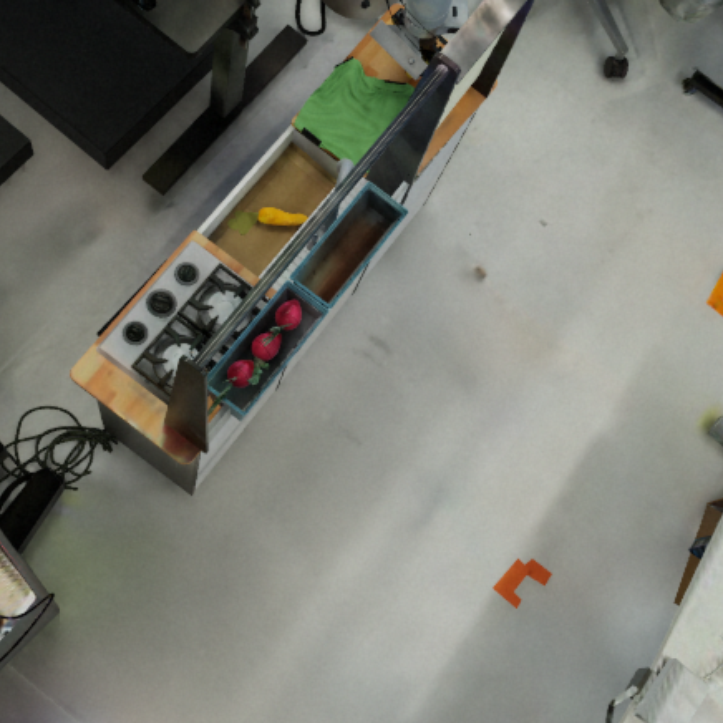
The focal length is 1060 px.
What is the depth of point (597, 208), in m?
3.015
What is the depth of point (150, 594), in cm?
252.9
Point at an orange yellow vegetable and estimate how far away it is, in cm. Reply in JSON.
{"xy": [244, 223], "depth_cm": 226.1}
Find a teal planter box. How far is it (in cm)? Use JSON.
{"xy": [345, 237], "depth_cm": 209.8}
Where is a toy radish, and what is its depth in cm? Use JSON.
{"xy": [246, 368], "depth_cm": 193.7}
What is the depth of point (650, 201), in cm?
305.5
